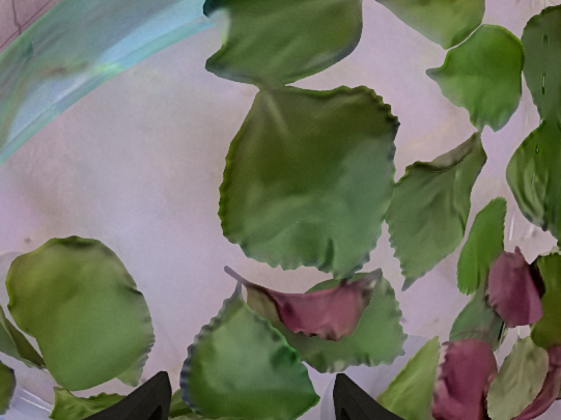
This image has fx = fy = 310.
Approach-axis distance from fingertips to the bright green leaf at (x=496, y=88), please.
(A) 1.6 inches (B) 0.4 inches (C) 3.1 inches (D) 0.8 inches
(A)
How much does the wrist need to advance for the fingertips to be even with the large oval leaf at (x=335, y=200) in inches?
0.7 inches
How far do I need to slide sideways to line up with the spot at pixel (x=541, y=295)?
(A) right by 7.7 inches (B) left by 7.7 inches
(A)
Robot, how far are your fingertips from the broad green leaf at (x=268, y=385) in inches?
0.4 inches
From the wrist camera view, how far is the spot at pixel (x=344, y=114) from the fingertips?
(A) 8.2 inches (B) 4.3 inches
(B)
